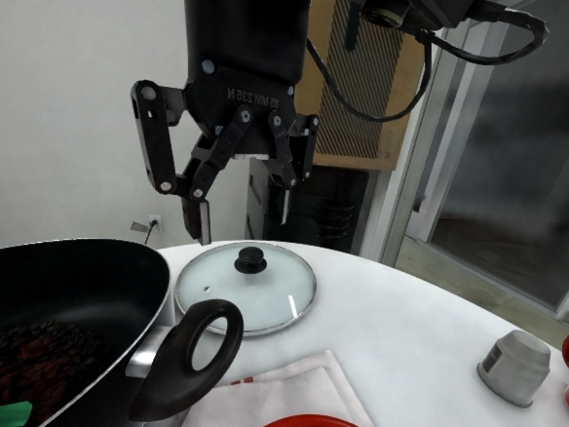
In this photo, of the grey shaker at (506,374) and the black pot at (154,357), the one closer to the camera is the black pot.
Pixel (137,14) appears at a camera distance of 87.4 cm.
Given pixel (355,420) and pixel (251,181), the farther one from the lens is pixel (251,181).
